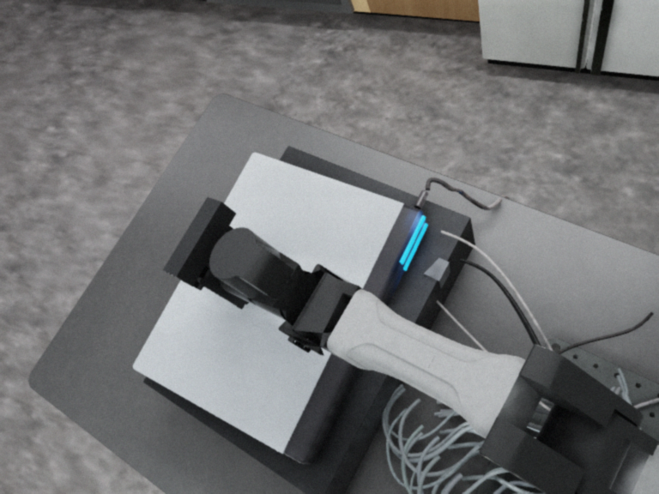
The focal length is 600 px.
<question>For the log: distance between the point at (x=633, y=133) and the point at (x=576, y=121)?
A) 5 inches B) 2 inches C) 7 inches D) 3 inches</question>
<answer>C</answer>
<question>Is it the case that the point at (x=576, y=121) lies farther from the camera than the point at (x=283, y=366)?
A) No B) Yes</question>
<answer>B</answer>
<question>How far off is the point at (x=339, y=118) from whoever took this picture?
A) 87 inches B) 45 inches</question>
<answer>A</answer>
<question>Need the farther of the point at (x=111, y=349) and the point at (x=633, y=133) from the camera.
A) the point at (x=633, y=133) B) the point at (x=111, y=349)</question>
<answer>A</answer>
